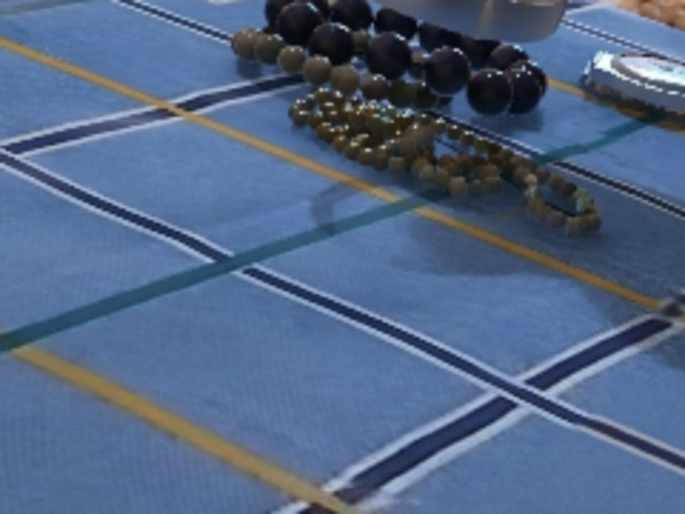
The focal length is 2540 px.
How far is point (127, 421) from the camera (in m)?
0.488
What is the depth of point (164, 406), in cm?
49.9
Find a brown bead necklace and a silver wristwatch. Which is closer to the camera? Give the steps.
Brown bead necklace: at (401, 135), depth ≈ 70.7 cm
Silver wristwatch: at (660, 92), depth ≈ 80.1 cm
Compare the depths: 70.7 < 80.1
Answer: brown bead necklace
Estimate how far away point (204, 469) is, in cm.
47.5
